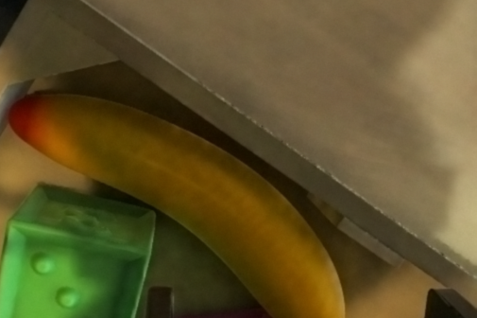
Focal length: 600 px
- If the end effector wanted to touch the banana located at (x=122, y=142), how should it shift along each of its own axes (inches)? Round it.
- Left: 2 inches, up: 1 inch, forward: 3 inches
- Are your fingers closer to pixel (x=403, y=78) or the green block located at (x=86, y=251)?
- The green block located at (x=86, y=251)
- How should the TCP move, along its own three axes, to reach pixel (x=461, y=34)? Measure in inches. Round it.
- Right: 4 inches, up: 3 inches, forward: 5 inches
